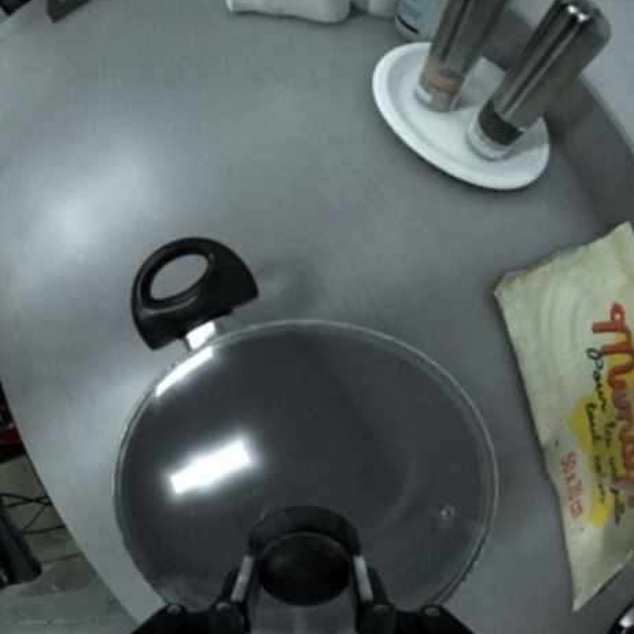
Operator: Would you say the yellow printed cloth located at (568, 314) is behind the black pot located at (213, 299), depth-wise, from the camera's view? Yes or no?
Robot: yes
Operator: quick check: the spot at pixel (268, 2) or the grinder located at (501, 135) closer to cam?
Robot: the grinder located at (501, 135)
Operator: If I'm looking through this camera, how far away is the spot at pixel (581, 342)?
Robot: approx. 30.2 cm
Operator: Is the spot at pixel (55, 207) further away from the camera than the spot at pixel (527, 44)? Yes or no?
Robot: yes
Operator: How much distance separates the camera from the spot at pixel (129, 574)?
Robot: approx. 26.7 cm
